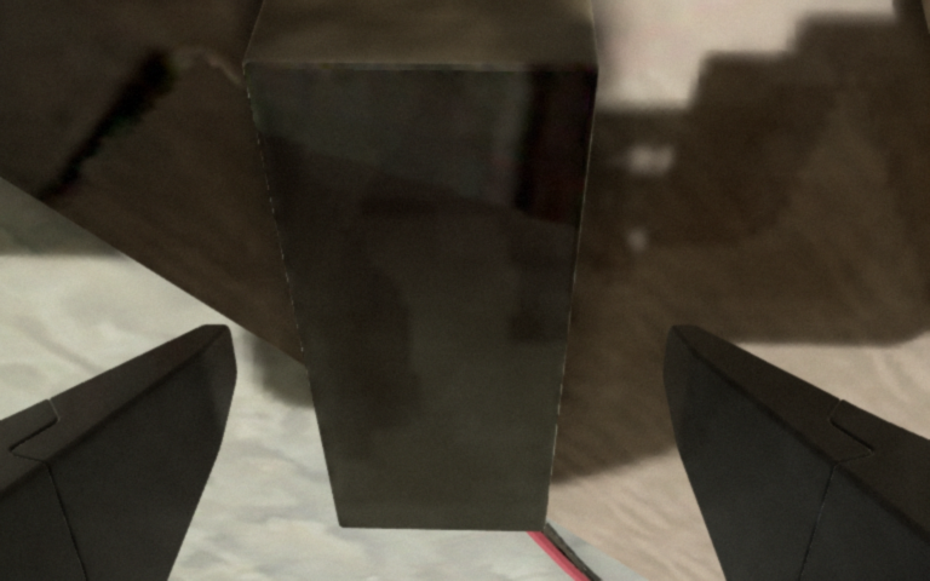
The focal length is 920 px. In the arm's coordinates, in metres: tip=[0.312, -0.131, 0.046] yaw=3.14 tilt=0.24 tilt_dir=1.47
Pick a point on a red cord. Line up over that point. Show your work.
Red cord: at (574, 573)
Spot straight below the gripper: (453, 271)
Error right in the picture ≈ 0.034 m
Error up in the picture ≈ -0.140 m
Picture right, in the arm's axes = (cos(yaw), sin(yaw)) = (cos(3.14), sin(3.14)) = (-1.000, 0.002)
Picture up, in the arm's axes = (-sin(yaw), cos(yaw)) = (-0.002, -1.000)
Move = error right × picture right + error up × picture up = 0.034 × (-1.000, 0.002) + (-0.140) × (-0.002, -1.000) = (-0.034, 0.140) m
New position = tip + move = (0.312, -0.131) + (-0.034, 0.140) = (0.278, 0.009) m
Length of the move = √((-0.034)² + 0.140²) = 0.144 m
Lined up to begin with (within 0.02 m)? 0.144 ≥ 0.02, so no
